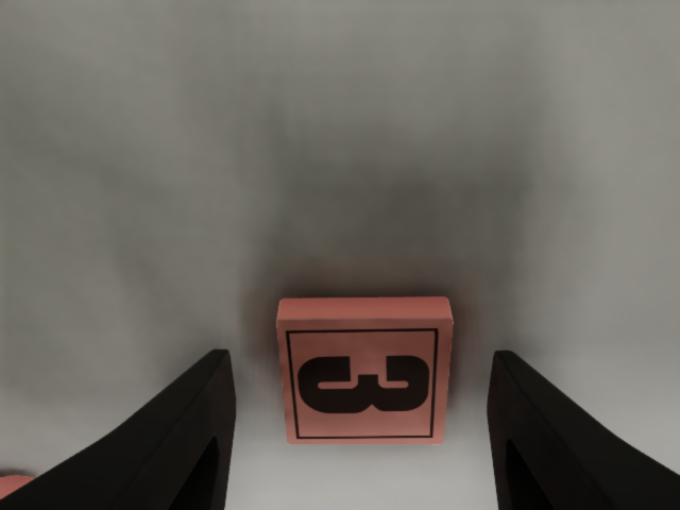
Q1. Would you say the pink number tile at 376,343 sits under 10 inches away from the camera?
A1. yep

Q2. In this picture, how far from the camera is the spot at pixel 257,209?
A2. 10.8 centimetres

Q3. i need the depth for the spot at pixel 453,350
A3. 12.2 centimetres

